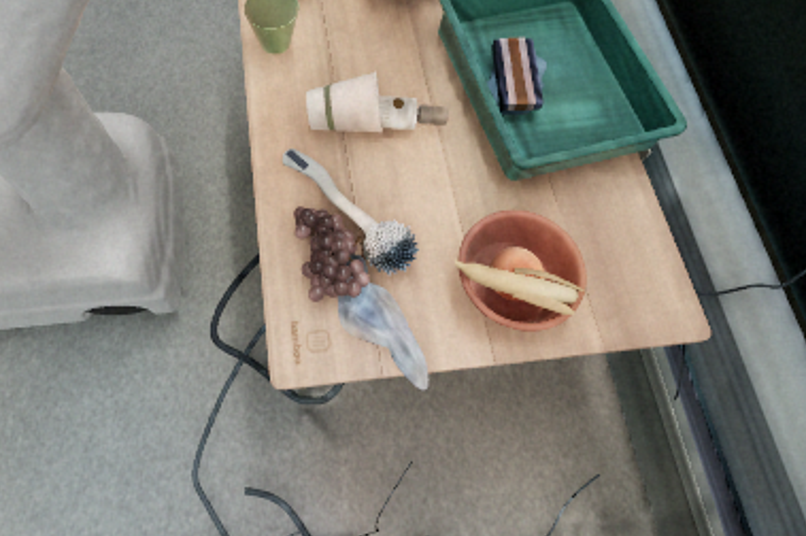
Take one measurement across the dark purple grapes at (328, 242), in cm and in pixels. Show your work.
Real size ≈ 13.1 cm
Opposite edges: (321, 208), (340, 295)
Size in the image = √((340 − 321)² + (295 − 208)²) = 89 px
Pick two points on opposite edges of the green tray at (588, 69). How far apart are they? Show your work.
Real size ≈ 26.8 cm
Opposite edges: (472, 104), (629, 30)
Size in the image = √((629 − 472)² + (104 − 30)²) = 174 px
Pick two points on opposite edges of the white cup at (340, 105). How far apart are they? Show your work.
Real size ≈ 10.5 cm
Opposite edges: (308, 108), (378, 102)
Size in the image = √((378 − 308)² + (108 − 102)²) = 70 px
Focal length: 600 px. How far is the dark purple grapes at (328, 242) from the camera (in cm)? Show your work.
Depth = focal length × real size ÷ size in the image = 600 × 13.1 ÷ 89 = 88.3 cm
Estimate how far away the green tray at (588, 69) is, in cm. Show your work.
Depth = focal length × real size ÷ size in the image = 600 × 26.8 ÷ 174 = 92.4 cm
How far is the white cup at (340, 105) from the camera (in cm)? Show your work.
Depth = focal length × real size ÷ size in the image = 600 × 10.5 ÷ 70 = 90.0 cm
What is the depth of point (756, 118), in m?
0.92
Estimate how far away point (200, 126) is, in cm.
148.7
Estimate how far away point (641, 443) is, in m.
1.17
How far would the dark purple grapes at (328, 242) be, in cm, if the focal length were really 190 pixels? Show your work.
Depth = focal length × real size ÷ size in the image = 190 × 13.1 ÷ 89 = 28.0 cm
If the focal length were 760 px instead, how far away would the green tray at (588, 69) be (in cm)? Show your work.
Depth = focal length × real size ÷ size in the image = 760 × 26.8 ÷ 174 = 117.1 cm
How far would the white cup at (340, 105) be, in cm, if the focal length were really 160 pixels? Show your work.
Depth = focal length × real size ÷ size in the image = 160 × 10.5 ÷ 70 = 24.0 cm
